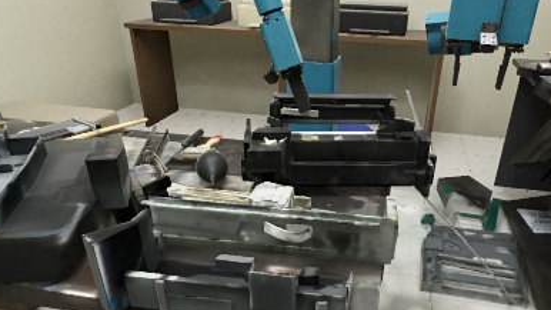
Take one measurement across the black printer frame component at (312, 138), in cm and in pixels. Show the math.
Actual size ≈ 34.8 cm
Edges: (244, 133), (432, 147)
Size in pixels = √((432 - 244)² + (147 - 133)²) = 189 px
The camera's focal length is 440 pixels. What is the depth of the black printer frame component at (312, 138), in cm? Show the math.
Depth = focal length × actual size / size in pixels = 440 × 34.8 / 189 = 81.0 cm
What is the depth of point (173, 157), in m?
0.905
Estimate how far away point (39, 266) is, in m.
0.555
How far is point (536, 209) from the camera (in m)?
2.050
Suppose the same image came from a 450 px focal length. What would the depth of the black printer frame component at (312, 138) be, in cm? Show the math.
Depth = focal length × actual size / size in pixels = 450 × 34.8 / 189 = 82.9 cm
